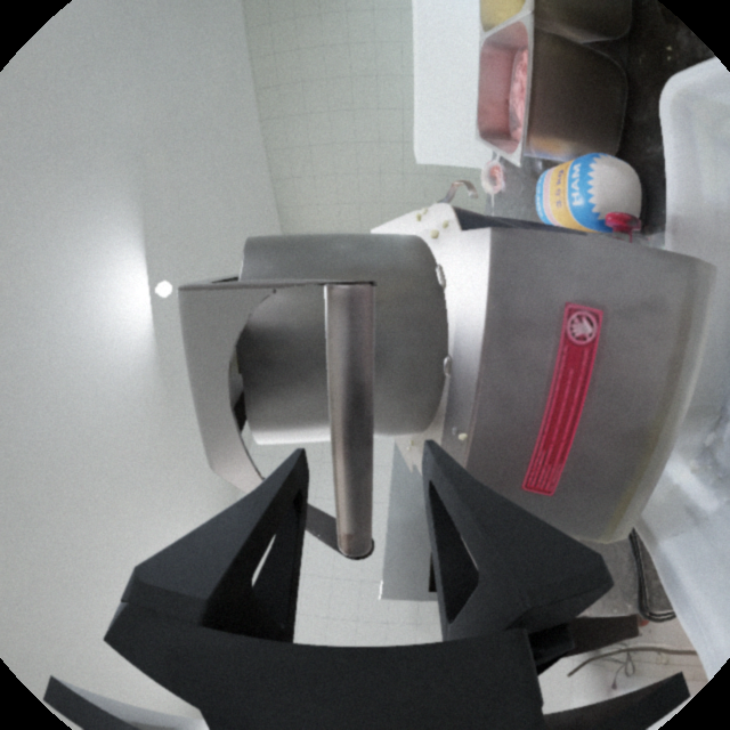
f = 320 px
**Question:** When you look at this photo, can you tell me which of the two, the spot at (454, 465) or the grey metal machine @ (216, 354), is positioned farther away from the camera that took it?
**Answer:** the grey metal machine @ (216, 354)

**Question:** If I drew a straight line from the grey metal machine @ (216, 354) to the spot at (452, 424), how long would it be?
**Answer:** 0.16 m

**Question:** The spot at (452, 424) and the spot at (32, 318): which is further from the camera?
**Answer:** the spot at (32, 318)

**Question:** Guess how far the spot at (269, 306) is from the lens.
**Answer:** 0.21 m

